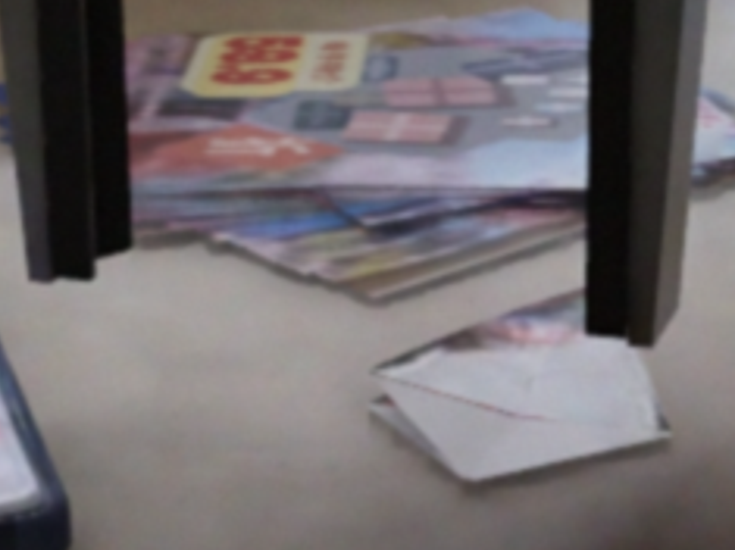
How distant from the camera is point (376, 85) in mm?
707

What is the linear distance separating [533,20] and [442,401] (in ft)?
0.878

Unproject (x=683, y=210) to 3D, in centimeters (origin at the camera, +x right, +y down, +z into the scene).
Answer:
(5.4, -1.1, 48.9)

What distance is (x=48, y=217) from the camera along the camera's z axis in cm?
51.1

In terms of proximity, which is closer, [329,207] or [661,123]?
[661,123]

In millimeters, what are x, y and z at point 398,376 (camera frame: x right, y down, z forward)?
(6, 19, 527)

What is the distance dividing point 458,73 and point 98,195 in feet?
0.694

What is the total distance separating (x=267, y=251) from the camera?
1.988 feet

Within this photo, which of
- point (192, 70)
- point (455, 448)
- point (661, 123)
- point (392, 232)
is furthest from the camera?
point (192, 70)

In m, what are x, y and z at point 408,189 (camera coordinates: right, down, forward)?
(0.009, -0.019, 0.636)

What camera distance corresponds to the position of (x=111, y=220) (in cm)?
52.4

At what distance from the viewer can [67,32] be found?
498 millimetres

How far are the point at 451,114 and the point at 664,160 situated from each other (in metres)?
0.216

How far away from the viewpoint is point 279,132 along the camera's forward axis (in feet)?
2.206

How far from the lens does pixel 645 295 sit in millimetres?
479

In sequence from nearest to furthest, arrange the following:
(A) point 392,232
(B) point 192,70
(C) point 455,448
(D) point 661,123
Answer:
(D) point 661,123, (C) point 455,448, (A) point 392,232, (B) point 192,70

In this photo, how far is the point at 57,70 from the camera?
1.643 ft

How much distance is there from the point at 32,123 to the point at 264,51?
0.787 ft

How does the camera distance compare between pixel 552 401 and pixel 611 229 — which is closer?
pixel 611 229

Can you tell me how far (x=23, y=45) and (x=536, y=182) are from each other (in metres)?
0.167

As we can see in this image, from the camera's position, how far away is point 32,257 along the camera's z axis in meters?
0.514

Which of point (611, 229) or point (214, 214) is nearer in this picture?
point (611, 229)

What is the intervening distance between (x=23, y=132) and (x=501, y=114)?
7.87 inches
